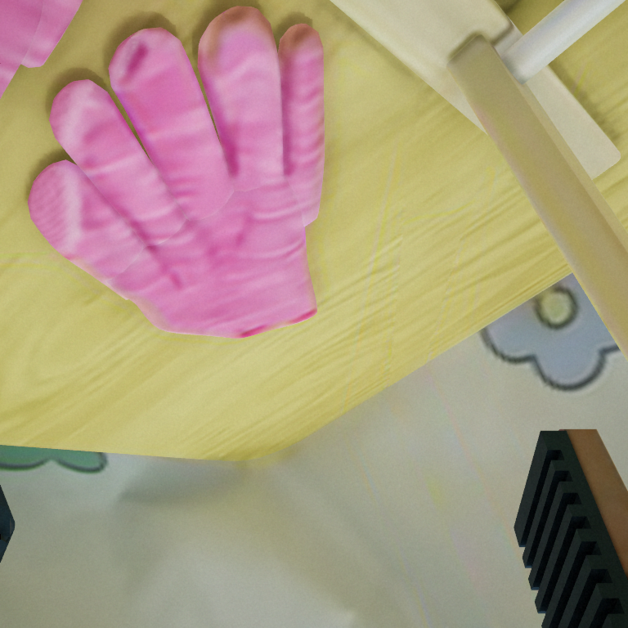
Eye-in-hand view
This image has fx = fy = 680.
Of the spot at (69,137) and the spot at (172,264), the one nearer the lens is the spot at (69,137).
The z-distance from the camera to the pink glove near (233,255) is 25.9 centimeters.
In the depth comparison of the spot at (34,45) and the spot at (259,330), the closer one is the spot at (34,45).
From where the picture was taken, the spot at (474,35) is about 20.9 centimeters away.
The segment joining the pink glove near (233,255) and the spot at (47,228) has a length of 6.7 centimeters.
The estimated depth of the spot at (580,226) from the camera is 18.1 centimeters.
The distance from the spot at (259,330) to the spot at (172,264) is 7.3 centimeters.
